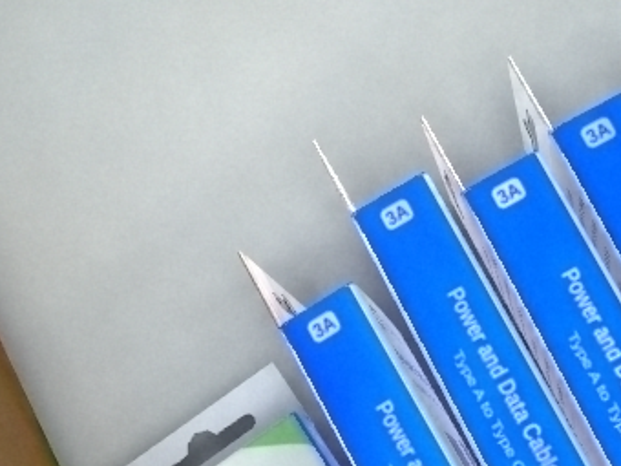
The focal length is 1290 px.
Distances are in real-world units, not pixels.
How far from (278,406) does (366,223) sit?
80 mm

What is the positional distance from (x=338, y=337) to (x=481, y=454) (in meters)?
0.046

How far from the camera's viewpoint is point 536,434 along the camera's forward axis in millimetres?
298

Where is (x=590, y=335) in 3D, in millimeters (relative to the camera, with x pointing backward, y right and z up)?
(-300, 66, -24)

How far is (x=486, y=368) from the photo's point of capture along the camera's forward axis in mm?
305

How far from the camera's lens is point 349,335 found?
0.318 m

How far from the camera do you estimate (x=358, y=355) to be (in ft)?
1.036

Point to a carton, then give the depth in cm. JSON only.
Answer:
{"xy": [457, 349], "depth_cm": 30.9}

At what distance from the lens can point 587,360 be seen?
299 millimetres

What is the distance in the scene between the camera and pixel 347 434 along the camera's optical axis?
0.311 metres

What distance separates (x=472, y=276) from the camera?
31.3cm

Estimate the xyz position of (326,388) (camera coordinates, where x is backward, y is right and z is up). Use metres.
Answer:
(-0.316, 0.004, -0.038)

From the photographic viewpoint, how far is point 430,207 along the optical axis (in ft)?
1.054
